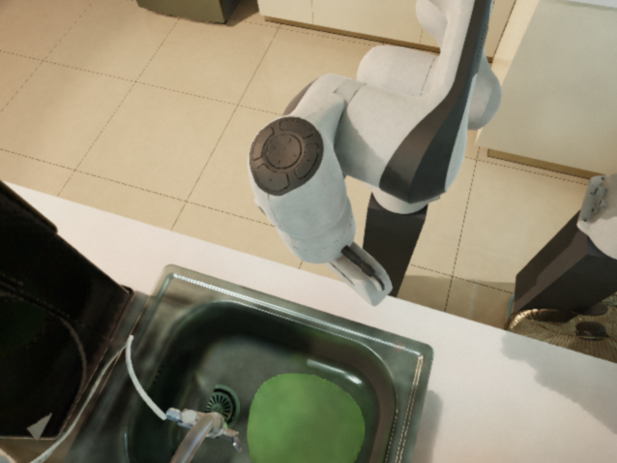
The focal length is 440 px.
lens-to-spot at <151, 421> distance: 34.8 in
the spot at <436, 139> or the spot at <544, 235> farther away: the spot at <544, 235>
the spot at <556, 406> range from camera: 30.4 in
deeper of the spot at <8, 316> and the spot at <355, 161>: the spot at <8, 316>
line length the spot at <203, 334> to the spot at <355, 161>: 27.4 in
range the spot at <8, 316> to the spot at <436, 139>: 23.9 in
